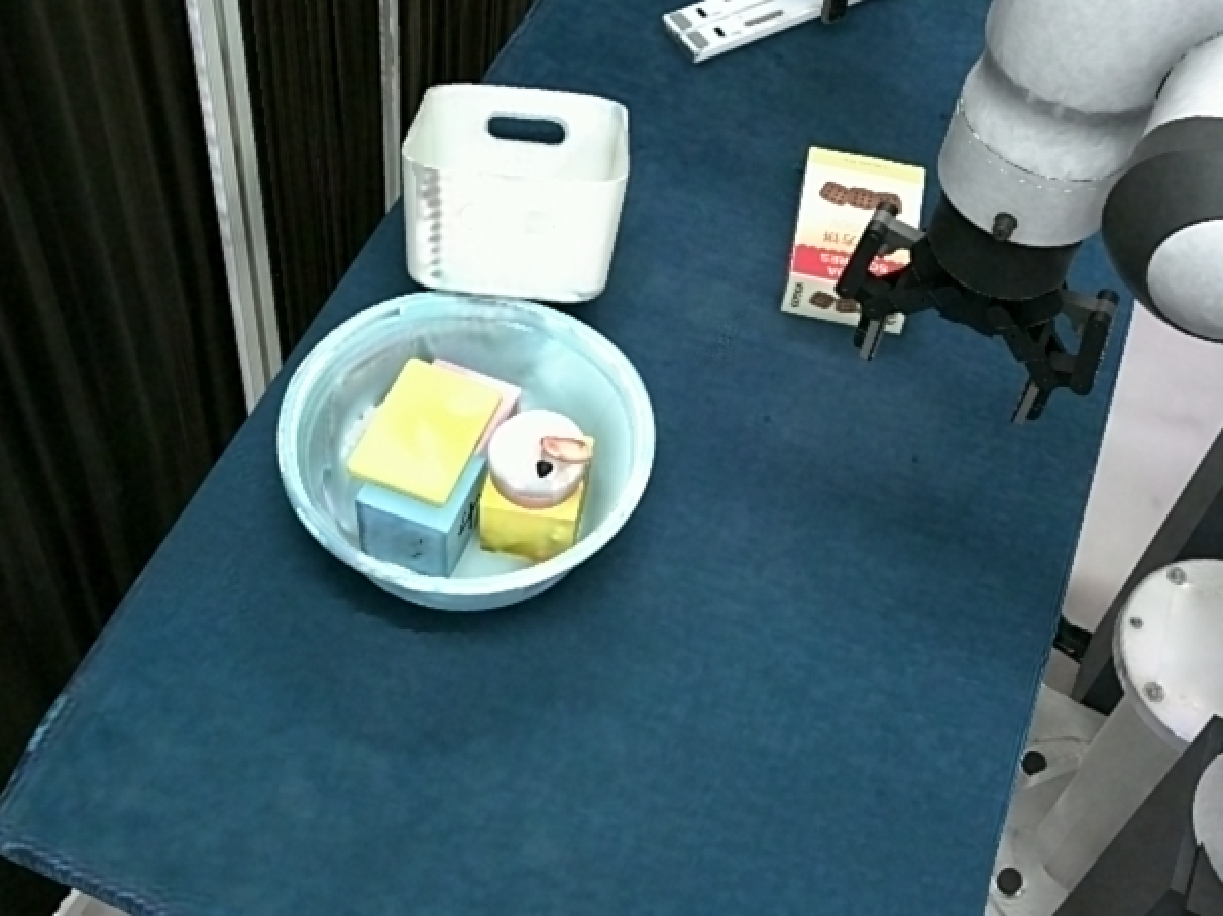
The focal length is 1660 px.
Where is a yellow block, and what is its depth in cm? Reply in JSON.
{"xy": [451, 408], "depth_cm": 117.3}
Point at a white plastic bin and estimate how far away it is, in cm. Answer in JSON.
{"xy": [505, 241], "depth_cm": 118.9}
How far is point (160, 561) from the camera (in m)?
1.166
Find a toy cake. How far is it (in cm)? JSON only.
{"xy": [533, 440], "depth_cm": 114.0}
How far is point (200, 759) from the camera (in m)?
1.079
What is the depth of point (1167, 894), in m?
1.099
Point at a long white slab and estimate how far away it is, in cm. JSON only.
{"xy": [735, 15], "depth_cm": 157.8}
